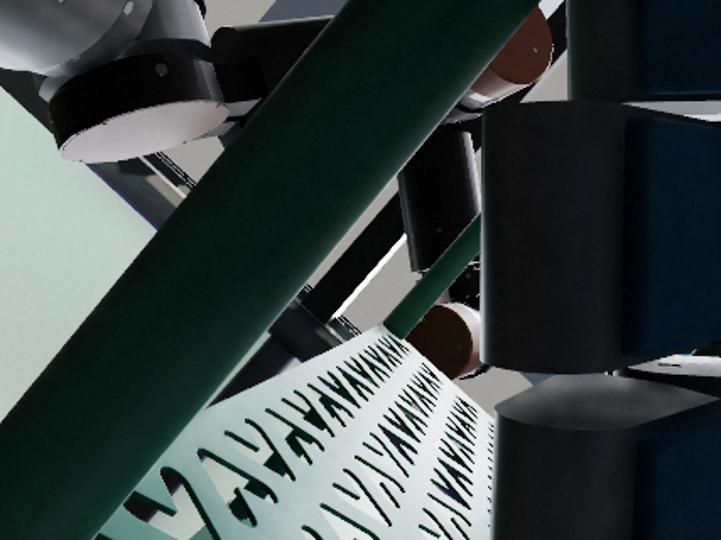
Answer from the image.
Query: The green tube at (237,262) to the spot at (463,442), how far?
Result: about 38.0 cm
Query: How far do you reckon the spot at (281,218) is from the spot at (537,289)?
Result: about 3.9 cm
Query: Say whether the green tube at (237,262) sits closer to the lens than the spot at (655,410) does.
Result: no
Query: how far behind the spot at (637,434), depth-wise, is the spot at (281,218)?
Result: about 2.7 cm
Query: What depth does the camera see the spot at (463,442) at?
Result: about 45.8 cm
